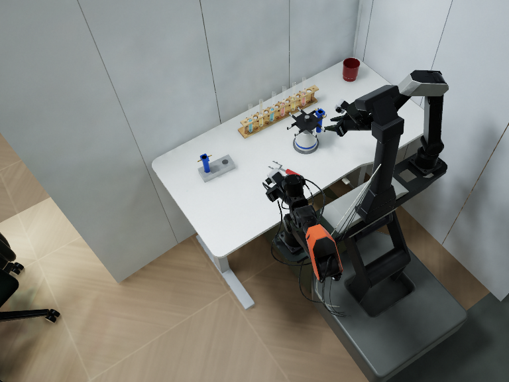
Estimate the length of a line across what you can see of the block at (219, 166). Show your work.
Physical span ≈ 15.5 cm
Opposite edges: (200, 176), (233, 160)
Span in pixels = √((233 − 200)² + (176 − 160)²) = 37 px
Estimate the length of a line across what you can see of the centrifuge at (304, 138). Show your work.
Physical span ≈ 18.0 cm
Opposite edges: (302, 153), (308, 113)
Span in pixels = √((308 − 302)² + (153 − 113)²) = 40 px
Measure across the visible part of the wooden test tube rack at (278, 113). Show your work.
Physical span ≈ 40.3 cm
Opposite edges: (238, 131), (314, 93)
Span in pixels = √((314 − 238)² + (131 − 93)²) = 85 px
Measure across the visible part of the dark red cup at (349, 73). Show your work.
Physical span ≈ 11.6 cm
Opposite edges: (349, 82), (351, 57)
Span in pixels = √((351 − 349)² + (82 − 57)²) = 25 px
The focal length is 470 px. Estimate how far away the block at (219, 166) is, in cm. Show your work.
Depth = focal length × physical span ÷ span in pixels = 470 × 15.5 ÷ 37 = 196.9 cm
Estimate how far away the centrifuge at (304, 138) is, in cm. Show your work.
Depth = focal length × physical span ÷ span in pixels = 470 × 18.0 ÷ 40 = 211.5 cm
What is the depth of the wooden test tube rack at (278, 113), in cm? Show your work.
Depth = focal length × physical span ÷ span in pixels = 470 × 40.3 ÷ 85 = 222.8 cm
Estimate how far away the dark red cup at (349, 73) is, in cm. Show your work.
Depth = focal length × physical span ÷ span in pixels = 470 × 11.6 ÷ 25 = 218.1 cm
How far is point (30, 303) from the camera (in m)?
2.57
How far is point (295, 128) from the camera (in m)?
2.17
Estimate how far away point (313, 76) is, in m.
2.36
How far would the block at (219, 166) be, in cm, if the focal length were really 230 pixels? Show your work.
Depth = focal length × physical span ÷ span in pixels = 230 × 15.5 ÷ 37 = 96.4 cm
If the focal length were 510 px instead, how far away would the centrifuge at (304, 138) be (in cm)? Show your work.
Depth = focal length × physical span ÷ span in pixels = 510 × 18.0 ÷ 40 = 229.5 cm
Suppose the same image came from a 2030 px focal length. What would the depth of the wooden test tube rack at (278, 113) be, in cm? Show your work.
Depth = focal length × physical span ÷ span in pixels = 2030 × 40.3 ÷ 85 = 962.5 cm
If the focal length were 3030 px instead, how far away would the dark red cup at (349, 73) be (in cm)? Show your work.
Depth = focal length × physical span ÷ span in pixels = 3030 × 11.6 ÷ 25 = 1405.9 cm
